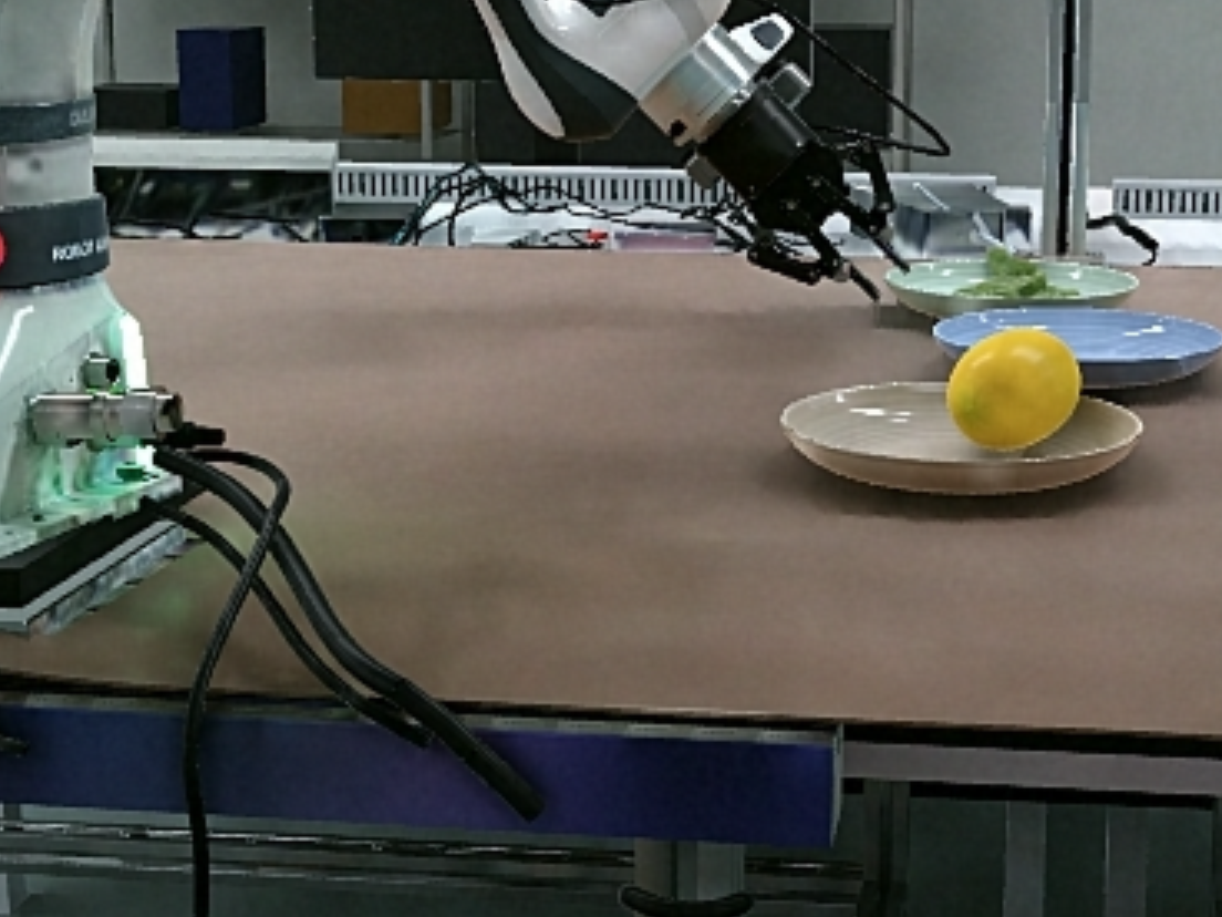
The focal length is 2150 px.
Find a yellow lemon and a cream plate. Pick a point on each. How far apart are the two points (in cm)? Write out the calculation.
Yellow lemon: at (1011, 370), depth ~ 119.0 cm
Cream plate: at (884, 430), depth ~ 125.2 cm
Difference across the image ~ 7.8 cm
Depth difference = 125.2 - 119.0 = 6.2 cm
Total distance = sqrt(difference across the image**2 + depth difference**2) = sqrt(7.8**2 + 6.2**2) = 10.0 cm
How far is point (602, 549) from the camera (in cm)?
102.7
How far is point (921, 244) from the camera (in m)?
2.038
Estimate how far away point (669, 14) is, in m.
1.498
